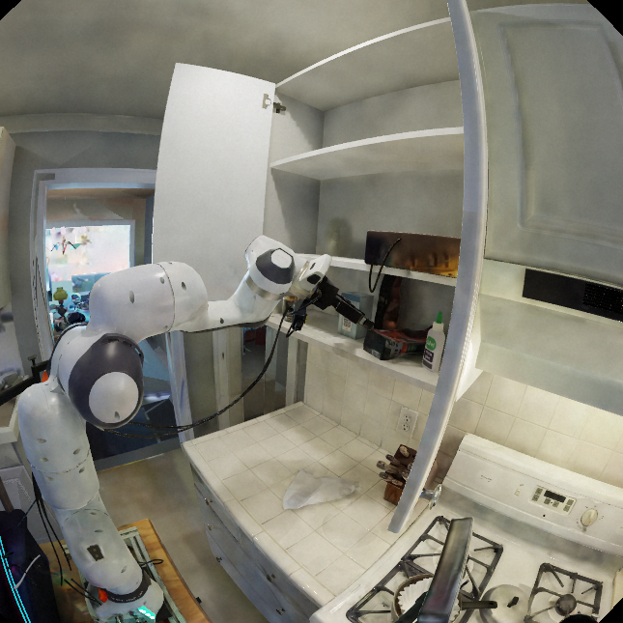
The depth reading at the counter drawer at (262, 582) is 26.7in.
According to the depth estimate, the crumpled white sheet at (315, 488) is 32.6in from the camera.
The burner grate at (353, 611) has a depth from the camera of 15.6in.
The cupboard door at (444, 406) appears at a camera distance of 8.4in.
